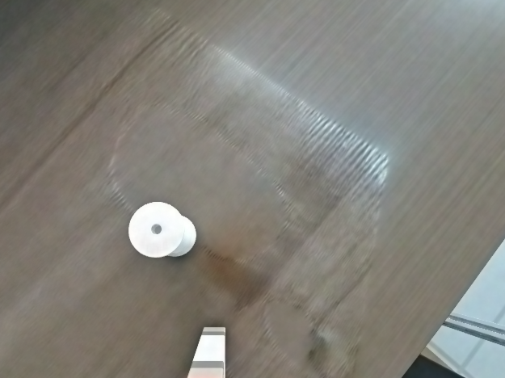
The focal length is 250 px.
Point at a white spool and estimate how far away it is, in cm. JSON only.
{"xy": [156, 221], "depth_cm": 13.5}
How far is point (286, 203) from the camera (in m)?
0.187
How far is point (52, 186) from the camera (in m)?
0.189
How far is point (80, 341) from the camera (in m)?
0.174
